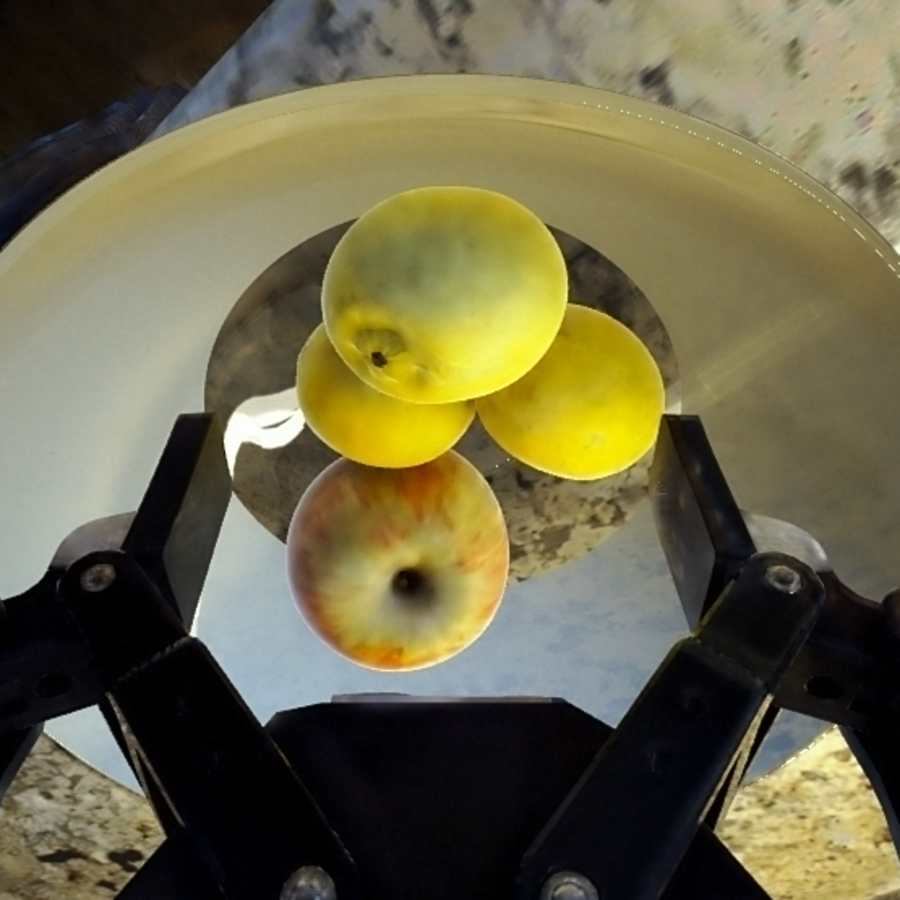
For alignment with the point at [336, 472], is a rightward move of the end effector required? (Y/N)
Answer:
N
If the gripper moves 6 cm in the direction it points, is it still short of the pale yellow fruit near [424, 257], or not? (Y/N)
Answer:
N
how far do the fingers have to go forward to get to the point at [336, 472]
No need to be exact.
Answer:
3 in
